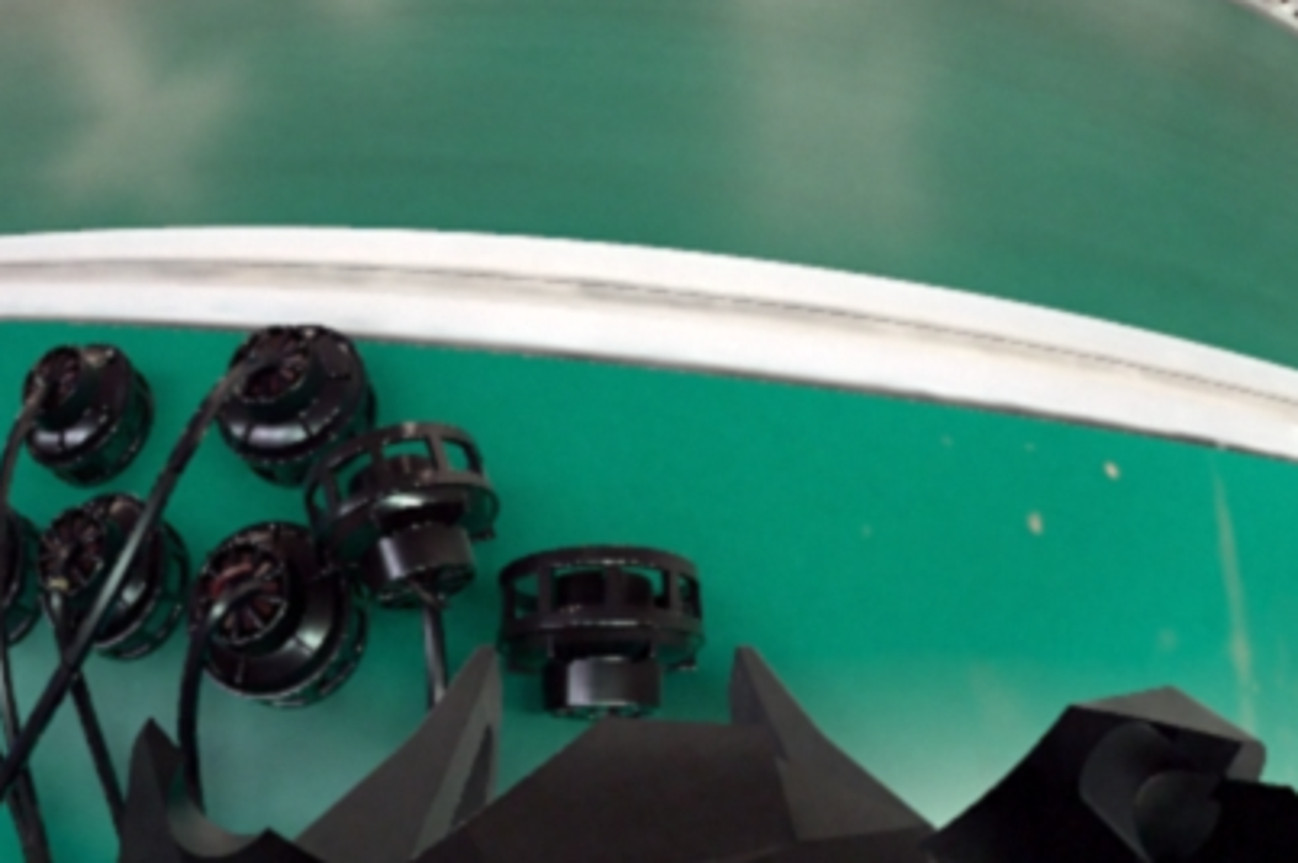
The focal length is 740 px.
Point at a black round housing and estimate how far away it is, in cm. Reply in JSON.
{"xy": [610, 658], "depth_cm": 12.1}
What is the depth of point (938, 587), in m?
0.15
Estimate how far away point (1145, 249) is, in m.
0.21
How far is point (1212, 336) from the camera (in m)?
0.20
